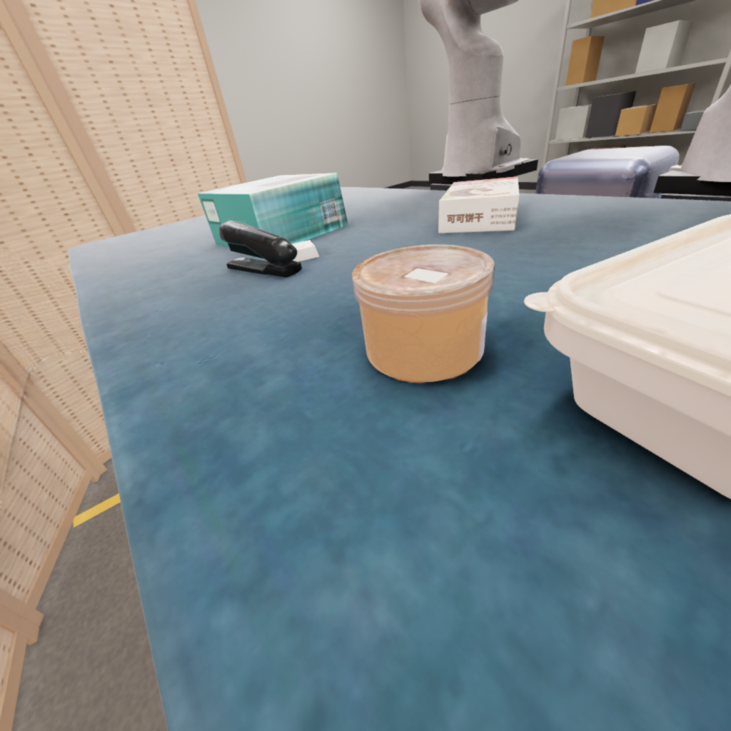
Q1. What's the range from the camera to the jar at pixel (x=407, y=344) (centimetres)? Tell me briefly.
A1. Estimated at 19.8 cm.

Q2. What's the range from the camera to the black stapler at pixel (x=237, y=239) (centimetres)? Tell me briefly.
A2. Estimated at 42.3 cm.

Q3. What's the range from the camera to the beige lidded food container at pixel (x=634, y=400) (centimetres)? Tell me briefly.
A3. Estimated at 14.3 cm.

Q4. What's the range from the camera to the cookie box at pixel (x=496, y=213) (centimetres)? Tell me briefly.
A4. Estimated at 45.0 cm.

